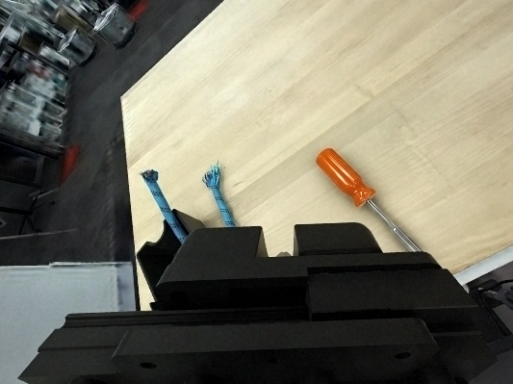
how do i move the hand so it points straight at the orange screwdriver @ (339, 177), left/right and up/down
7.1 cm to the right, then 1.5 cm up
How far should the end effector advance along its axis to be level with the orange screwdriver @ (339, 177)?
approximately 10.8 cm
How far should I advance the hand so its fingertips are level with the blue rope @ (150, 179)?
approximately 14.0 cm
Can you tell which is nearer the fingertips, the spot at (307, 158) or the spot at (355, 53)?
the spot at (307, 158)
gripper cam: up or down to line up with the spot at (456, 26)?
up
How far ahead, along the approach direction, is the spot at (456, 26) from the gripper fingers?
approximately 24.6 cm
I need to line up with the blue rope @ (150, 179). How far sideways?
18.6 cm to the left
